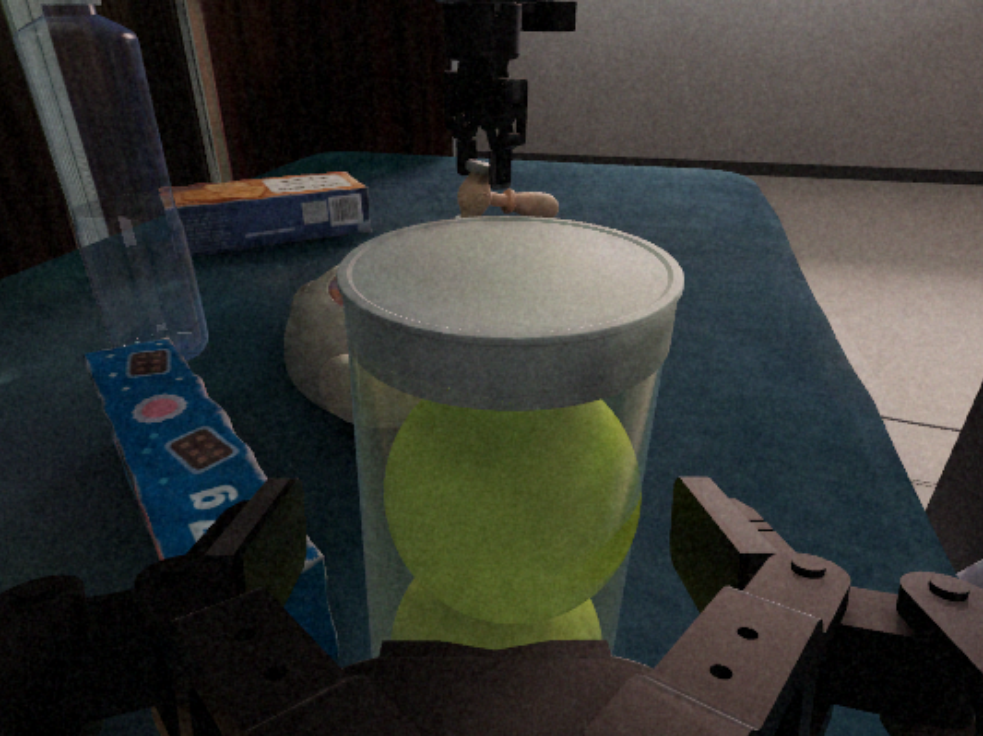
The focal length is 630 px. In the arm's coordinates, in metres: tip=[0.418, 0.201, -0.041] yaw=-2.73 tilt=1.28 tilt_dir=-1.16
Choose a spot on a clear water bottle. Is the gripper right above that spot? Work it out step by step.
Clear water bottle: pixel (82, 67)
Going straight down, the gripper lands at: (487, 611)
Offset right in the image ≈ -0.215 m
Offset up in the image ≈ 0.259 m
Image right, in the arm's axes = (cos(yaw), sin(yaw)) = (cos(-2.73), sin(-2.73)) = (-0.916, -0.400)
Image up, in the arm's axes = (-sin(yaw), cos(yaw)) = (0.400, -0.916)
Move = offset right × image right + offset up × image up = -0.215 × (-0.916, -0.400) + 0.259 × (0.400, -0.916) = (0.301, -0.151) m
Goal = tip + move = (0.418, 0.201) + (0.301, -0.151) = (0.719, 0.050) m
Distance to move = √(0.301² + (-0.151)²) = 0.337 m
Lined up (within 0.02 m)? 0.337 ≥ 0.02, so no
